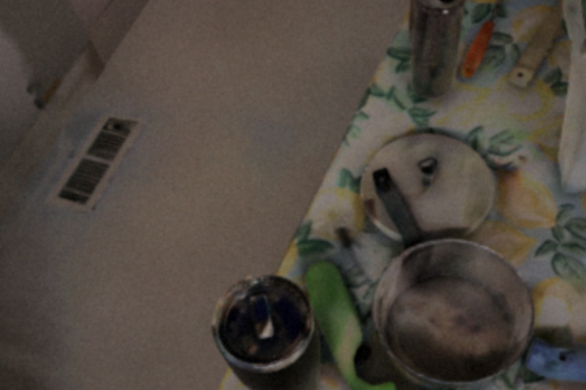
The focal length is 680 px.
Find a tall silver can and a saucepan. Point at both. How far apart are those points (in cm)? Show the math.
Tall silver can: at (445, 17), depth ≈ 75.5 cm
Saucepan: at (425, 313), depth ≈ 73.6 cm
Gap in the image plane ≈ 33.0 cm
Depth gap = 75.5 − 73.6 = 1.9 cm
Total distance = √(gap in the image plane² + depth gap²) = √(33.0² + 1.9²) = 33.1 cm
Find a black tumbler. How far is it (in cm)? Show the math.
Pixel: (261, 313)
Edge pixels: (228, 365), (315, 322)
Size in pixels = √((315 − 228)² + (365 − 322)²) = 97 px
Physical size ≈ 8.2 cm
Distance from the camera = focal length × physical size / size in pixels = 680 × 8.2 / 97 = 57.5 cm
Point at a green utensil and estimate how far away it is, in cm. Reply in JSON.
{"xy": [341, 325], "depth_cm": 72.0}
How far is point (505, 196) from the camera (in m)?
0.80
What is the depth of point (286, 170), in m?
1.79
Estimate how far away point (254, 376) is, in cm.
57.3
